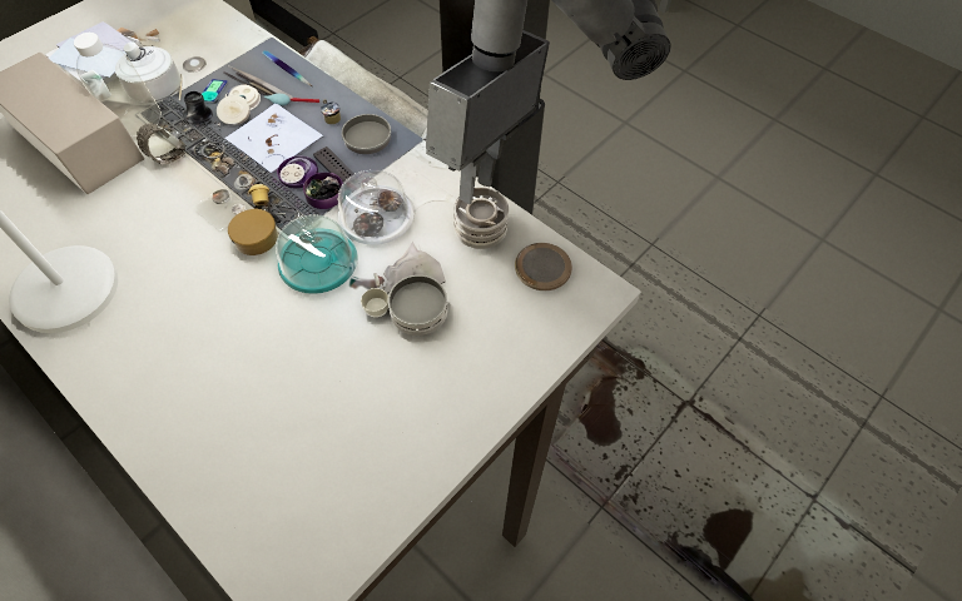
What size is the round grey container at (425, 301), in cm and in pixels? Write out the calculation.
Actual span: about 6.9 cm
Endpoints: (388, 302), (447, 302)
Span in the image = 447 - 388 = 59 px
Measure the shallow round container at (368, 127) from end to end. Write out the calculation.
Actual span: about 6.8 cm
Endpoints: (342, 133), (390, 133)
Span in the image = 390 - 342 = 48 px
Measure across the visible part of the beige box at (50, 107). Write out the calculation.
Actual span: about 20.9 cm
Endpoints: (7, 68), (122, 173)
Span in the image = sqrt((122 - 7)^2 + (173 - 68)^2) = 156 px
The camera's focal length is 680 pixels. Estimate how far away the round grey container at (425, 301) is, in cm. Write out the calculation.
Depth = focal length * actual span / span in the image = 680 * 6.9 / 59 = 79.5 cm
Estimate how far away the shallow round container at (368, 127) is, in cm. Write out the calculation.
Depth = focal length * actual span / span in the image = 680 * 6.8 / 48 = 96.3 cm
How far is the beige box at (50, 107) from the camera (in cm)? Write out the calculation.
Depth = focal length * actual span / span in the image = 680 * 20.9 / 156 = 91.1 cm
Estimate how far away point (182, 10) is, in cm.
111.6
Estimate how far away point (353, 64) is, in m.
1.107
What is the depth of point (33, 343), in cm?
78.2
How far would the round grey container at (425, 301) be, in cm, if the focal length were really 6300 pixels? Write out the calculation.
Depth = focal length * actual span / span in the image = 6300 * 6.9 / 59 = 736.8 cm
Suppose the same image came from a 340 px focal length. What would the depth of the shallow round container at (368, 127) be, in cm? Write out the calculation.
Depth = focal length * actual span / span in the image = 340 * 6.8 / 48 = 48.2 cm
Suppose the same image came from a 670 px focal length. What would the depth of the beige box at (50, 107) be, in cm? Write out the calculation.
Depth = focal length * actual span / span in the image = 670 * 20.9 / 156 = 89.8 cm
